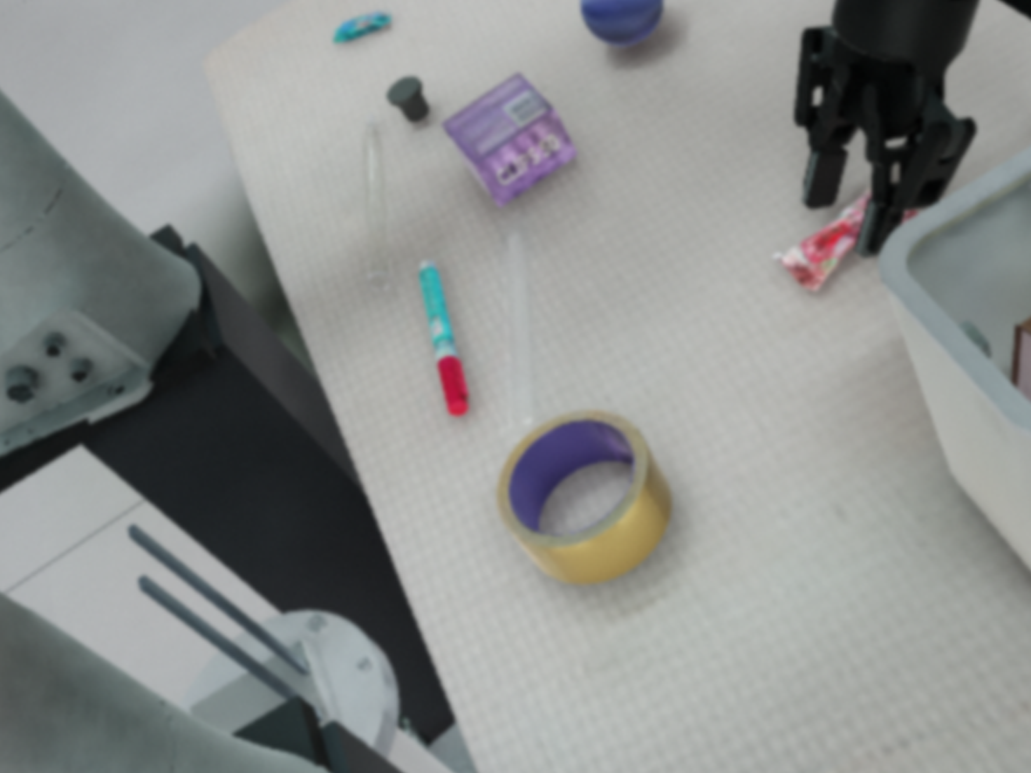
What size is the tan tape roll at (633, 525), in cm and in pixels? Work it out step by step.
Physical size ≈ 10.0 cm
Edges: (533, 431), (639, 563)
Size in pixels = √((639 − 533)² + (563 − 431)²) = 169 px
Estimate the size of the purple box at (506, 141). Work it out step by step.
Physical size ≈ 8.2 cm
Edges: (466, 168), (555, 109)
Size in pixels = √((555 − 466)² + (168 − 109)²) = 107 px
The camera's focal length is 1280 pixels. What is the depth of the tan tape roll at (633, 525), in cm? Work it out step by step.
Depth = focal length × physical size ÷ size in pixels = 1280 × 10.0 ÷ 169 = 75.7 cm
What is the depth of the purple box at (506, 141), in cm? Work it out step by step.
Depth = focal length × physical size ÷ size in pixels = 1280 × 8.2 ÷ 107 = 98.1 cm
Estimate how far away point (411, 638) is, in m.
1.315
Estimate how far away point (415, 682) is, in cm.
137.0
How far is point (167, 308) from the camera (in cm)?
97.9
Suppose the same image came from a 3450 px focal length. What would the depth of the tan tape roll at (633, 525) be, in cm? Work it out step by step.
Depth = focal length × physical size ÷ size in pixels = 3450 × 10.0 ÷ 169 = 204.1 cm
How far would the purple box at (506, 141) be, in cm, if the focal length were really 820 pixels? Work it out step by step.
Depth = focal length × physical size ÷ size in pixels = 820 × 8.2 ÷ 107 = 62.8 cm
